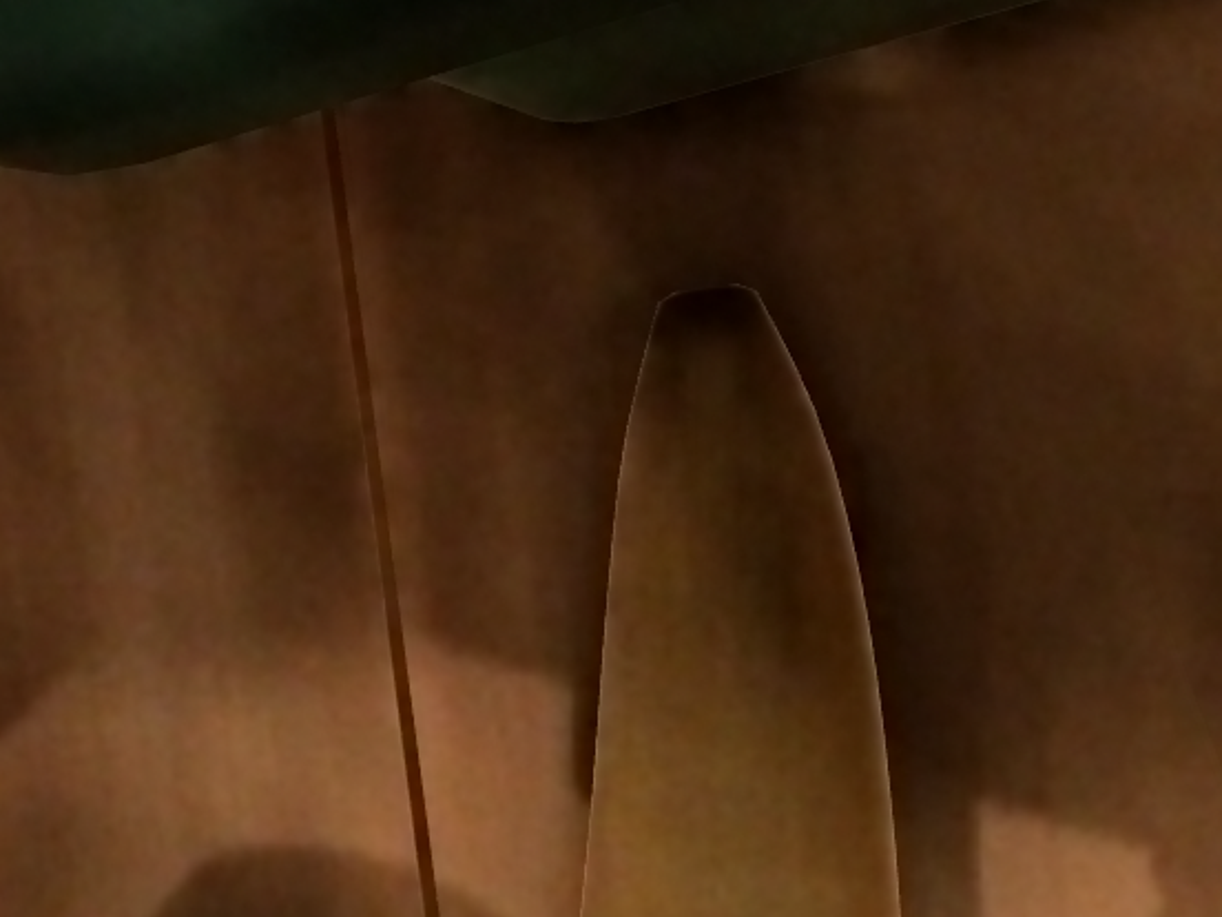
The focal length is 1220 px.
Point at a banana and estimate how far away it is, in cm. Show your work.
Pixel: (786, 816)
Edges: (602, 666), (874, 666)
Apparent size = 874 - 602 = 272 px
Actual size ~ 2.3 cm
Depth = focal length * actual size / apparent size = 1220 * 2.3 / 272 = 10.3 cm
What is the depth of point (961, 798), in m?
0.12
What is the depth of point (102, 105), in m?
0.06
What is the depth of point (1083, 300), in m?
0.11
